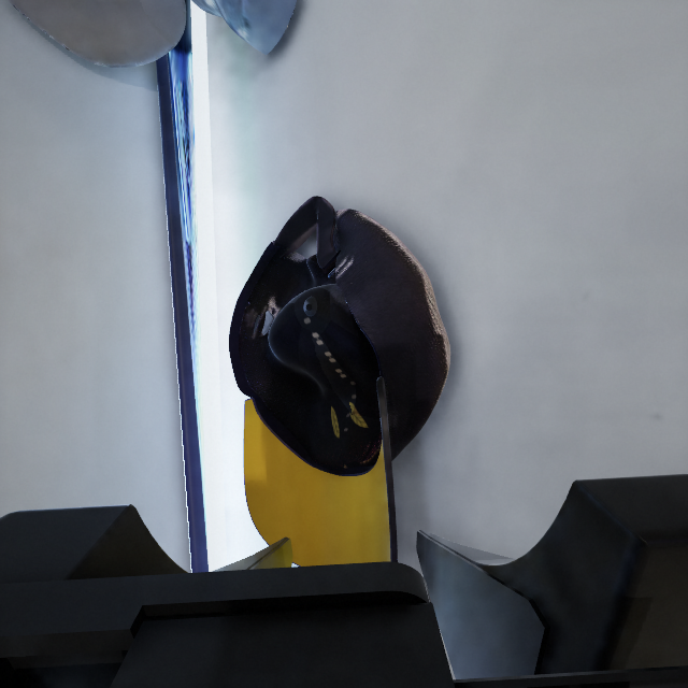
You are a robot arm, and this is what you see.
Does the camera see the black cap at 345,360 from a shorter distance than the surface at 85,272?
(a) Yes (b) No
a
Give me the range from the camera to the surface at 42,576.
(a) 3.5 centimetres (b) 1.6 centimetres
a
What's the z-distance of the surface at 126,333 from the camera?
(a) 56.6 centimetres (b) 31.3 centimetres
b
I'd like to know the distance between the surface at 48,484 and the black cap at 345,360.
(a) 37.2 centimetres (b) 26.2 centimetres
b
Find the distance between the surface at 405,285 and the camera.
(a) 62.2 centimetres (b) 117.2 centimetres (c) 33.0 centimetres (d) 17.5 centimetres
d
